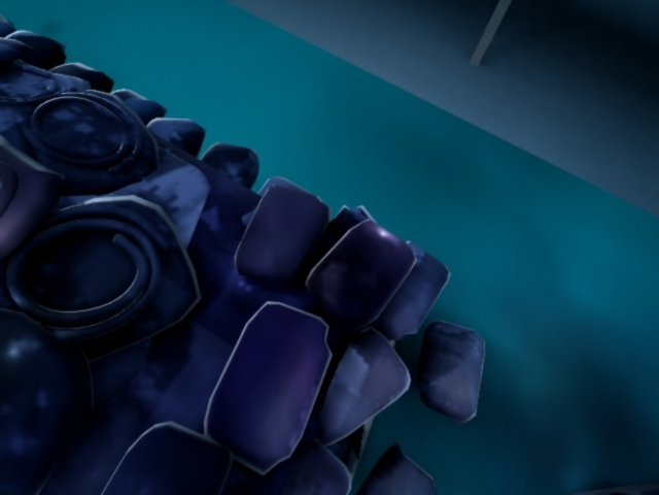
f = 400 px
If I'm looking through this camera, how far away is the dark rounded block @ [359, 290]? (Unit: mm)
243

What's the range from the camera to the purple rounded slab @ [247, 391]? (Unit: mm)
207

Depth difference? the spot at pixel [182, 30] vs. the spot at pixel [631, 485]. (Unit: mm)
212

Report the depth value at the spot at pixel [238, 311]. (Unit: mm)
257

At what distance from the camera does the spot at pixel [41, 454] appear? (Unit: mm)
179

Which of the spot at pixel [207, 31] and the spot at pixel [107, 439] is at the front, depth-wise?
spot at pixel [107, 439]

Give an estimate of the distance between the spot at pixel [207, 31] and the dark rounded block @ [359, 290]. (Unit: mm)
506

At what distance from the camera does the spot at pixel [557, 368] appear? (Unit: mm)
398

